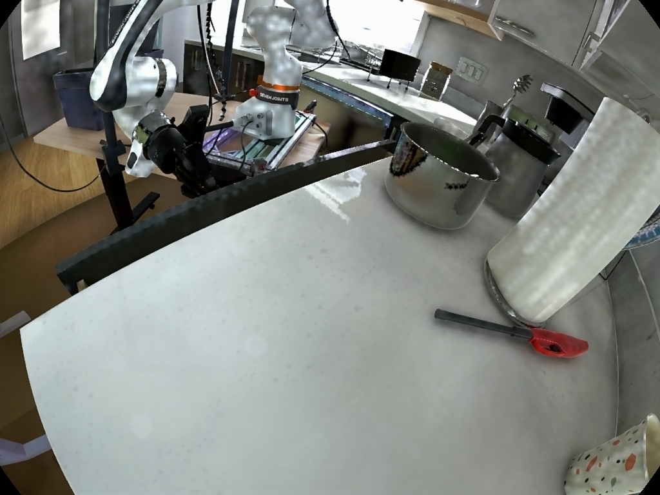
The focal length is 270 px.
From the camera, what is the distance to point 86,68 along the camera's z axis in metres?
0.522

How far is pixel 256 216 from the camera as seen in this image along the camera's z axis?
1.038 ft

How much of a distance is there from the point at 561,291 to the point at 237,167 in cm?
68.5

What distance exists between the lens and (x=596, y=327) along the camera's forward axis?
0.322 m

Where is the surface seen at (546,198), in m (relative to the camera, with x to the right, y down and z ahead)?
(0.255, -0.058, 0.247)

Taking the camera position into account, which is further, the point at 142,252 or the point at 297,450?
the point at 142,252

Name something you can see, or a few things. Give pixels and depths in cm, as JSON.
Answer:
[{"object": "silver saucepan", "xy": [444, 179], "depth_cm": 32.1}, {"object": "paper towel roll", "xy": [568, 222], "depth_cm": 21.1}, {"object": "long lighter", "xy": [577, 348], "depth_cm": 24.9}, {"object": "glass jar", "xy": [438, 86], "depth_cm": 101.4}, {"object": "steel roll holder", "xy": [512, 314], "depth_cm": 28.6}]

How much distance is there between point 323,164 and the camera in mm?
539

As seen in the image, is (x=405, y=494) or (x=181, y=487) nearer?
(x=181, y=487)

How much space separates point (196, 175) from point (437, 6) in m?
1.285

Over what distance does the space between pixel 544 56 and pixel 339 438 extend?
5.397 feet

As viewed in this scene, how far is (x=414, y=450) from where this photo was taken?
0.171 m

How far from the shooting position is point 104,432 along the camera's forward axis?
0.120 meters

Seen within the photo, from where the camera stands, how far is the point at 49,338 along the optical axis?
14.5cm

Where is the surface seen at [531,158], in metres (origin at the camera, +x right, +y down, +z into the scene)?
(0.389, -0.172, 0.407)

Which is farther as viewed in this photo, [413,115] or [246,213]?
[413,115]

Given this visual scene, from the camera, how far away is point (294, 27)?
1.742 feet

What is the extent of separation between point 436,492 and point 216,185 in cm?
50.7
